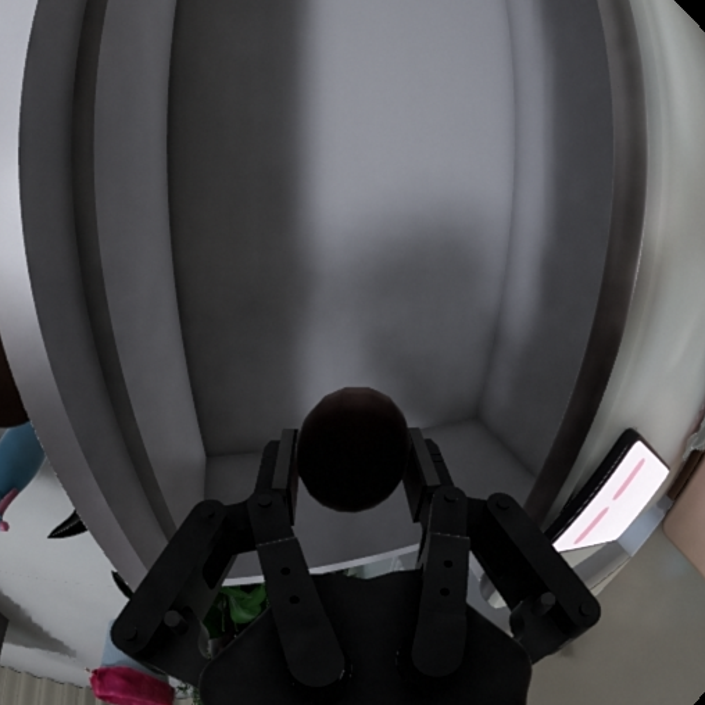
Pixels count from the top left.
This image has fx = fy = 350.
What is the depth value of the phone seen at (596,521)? Around 5.8 inches
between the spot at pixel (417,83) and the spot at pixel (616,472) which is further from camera The spot at pixel (417,83)
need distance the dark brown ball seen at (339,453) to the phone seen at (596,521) Around 6.2 inches
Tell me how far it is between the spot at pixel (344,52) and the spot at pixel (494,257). Around 8.3 inches
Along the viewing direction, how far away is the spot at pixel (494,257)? Around 11.4 inches
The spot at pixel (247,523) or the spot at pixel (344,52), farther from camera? The spot at pixel (344,52)
